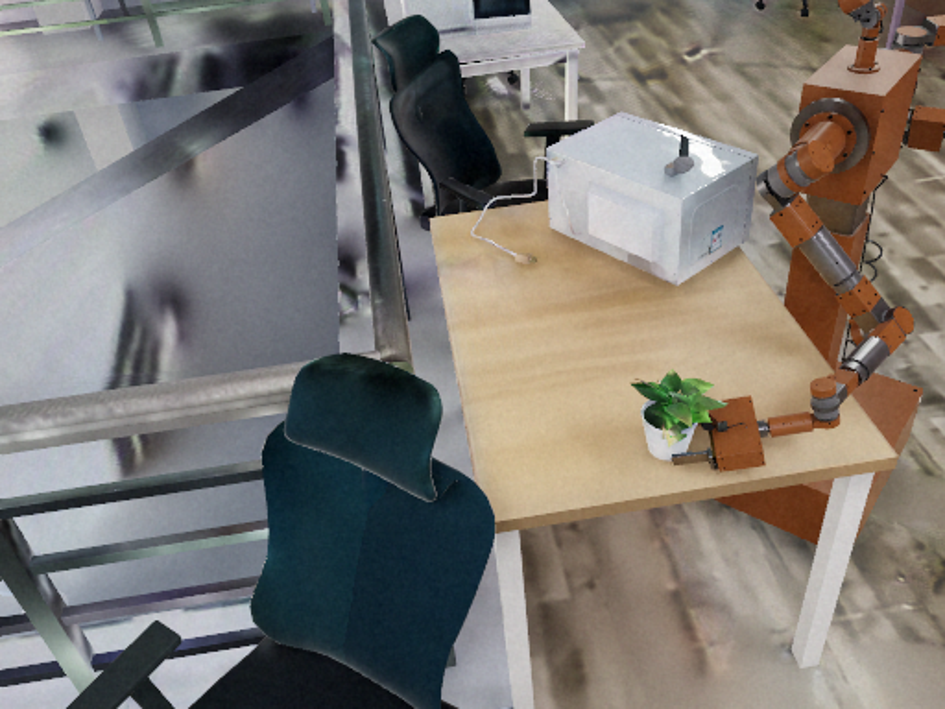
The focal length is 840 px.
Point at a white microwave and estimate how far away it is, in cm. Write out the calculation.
Position in the image: (624, 202)
Edge pixels: (546, 166), (749, 229)
Size in the image = √((749 − 546)² + (229 − 166)²) = 213 px
Actual size ≈ 56.6 cm
Distance = focal length × actual size / size in the image = 840 × 56.6 / 213 = 223.2 cm
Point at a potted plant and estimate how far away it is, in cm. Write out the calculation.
Position in the image: (665, 416)
Edge pixels: (642, 424), (716, 400)
Size in the image = √((716 − 642)² + (424 − 400)²) = 78 px
Actual size ≈ 14.7 cm
Distance = focal length × actual size / size in the image = 840 × 14.7 / 78 = 158.3 cm
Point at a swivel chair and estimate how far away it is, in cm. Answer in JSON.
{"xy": [355, 610], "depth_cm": 158.7}
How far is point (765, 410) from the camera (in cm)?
177.9
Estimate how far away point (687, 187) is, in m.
2.027
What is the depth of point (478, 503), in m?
1.412
